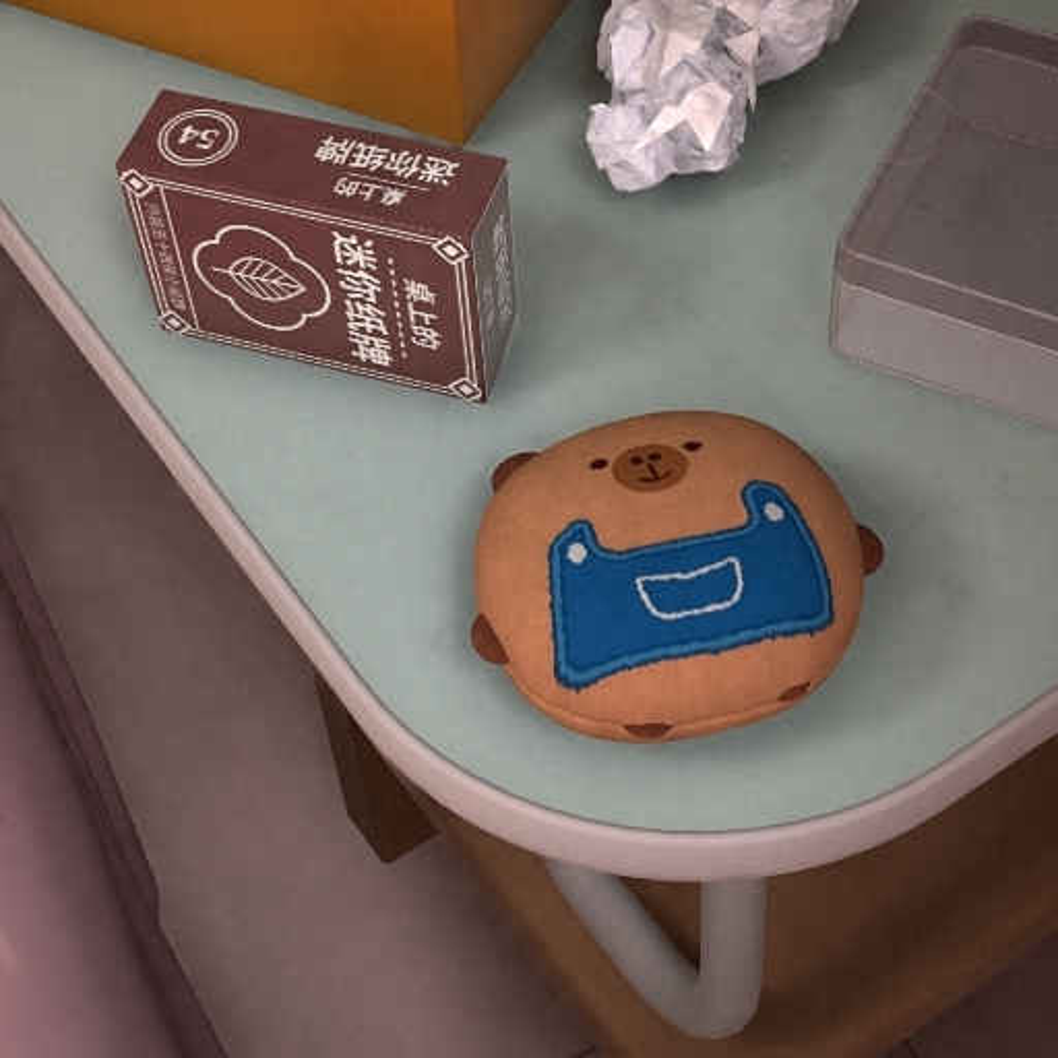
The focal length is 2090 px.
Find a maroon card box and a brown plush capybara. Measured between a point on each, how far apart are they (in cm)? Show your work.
Maroon card box: pixel (292, 257), depth ≈ 34.4 cm
Brown plush capybara: pixel (614, 523), depth ≈ 30.4 cm
Offset in the image plane ≈ 6.8 cm
Depth offset = 34.4 - 30.4 = 4.0 cm
Straight-line distance = sqrt(offset in the image plane^2 + depth offset^2) = sqrt(6.8^2 + 4.0^2) = 7.9 cm
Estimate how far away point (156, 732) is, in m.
0.966
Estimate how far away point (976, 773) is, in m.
0.319
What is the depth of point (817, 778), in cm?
31.4
